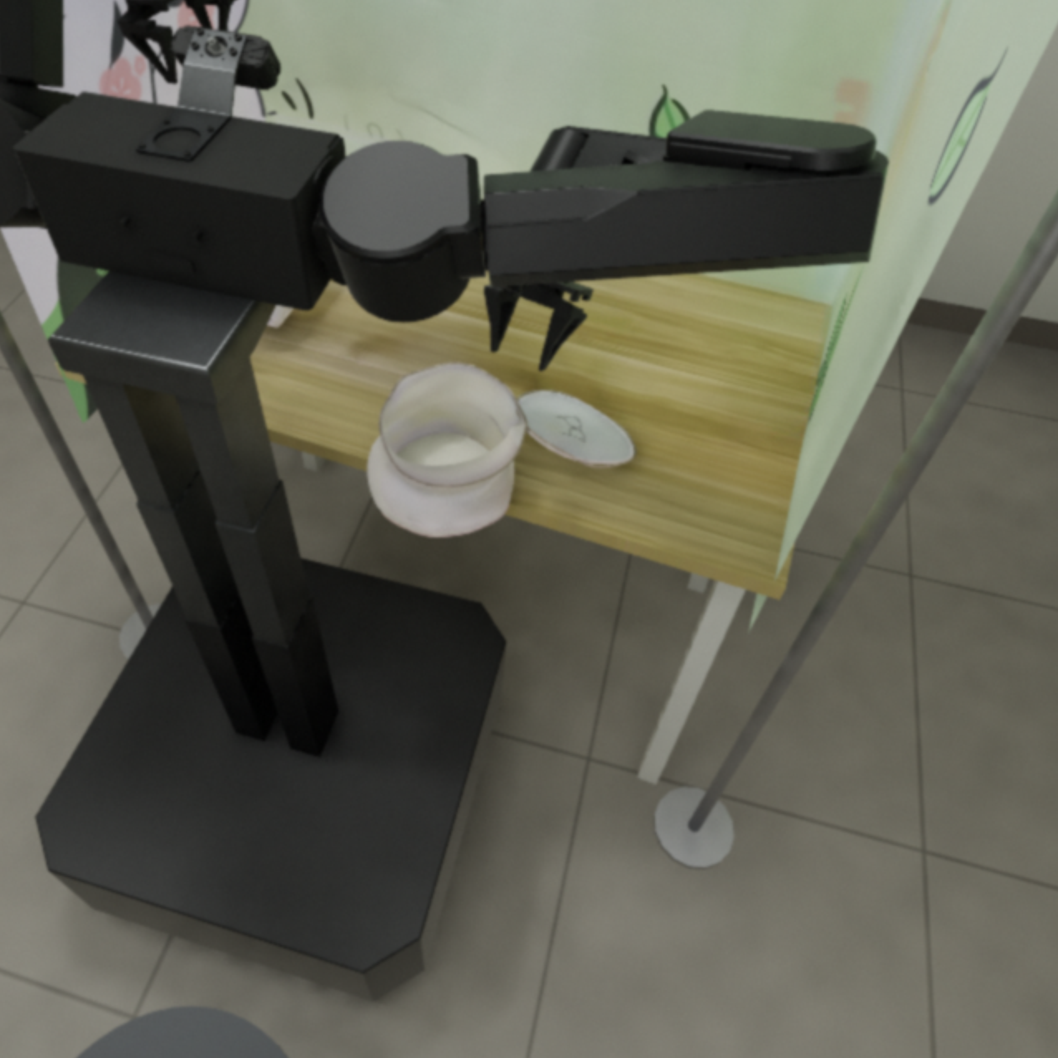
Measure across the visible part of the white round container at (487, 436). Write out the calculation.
Physical span ≈ 17.8 cm
Edge pixels: (454, 361), (512, 490)
Span in pixels = √((512 - 454)² + (490 - 361)²) = 141 px
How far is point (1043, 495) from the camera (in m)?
2.093
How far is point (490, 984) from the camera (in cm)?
141.1
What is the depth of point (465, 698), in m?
1.461
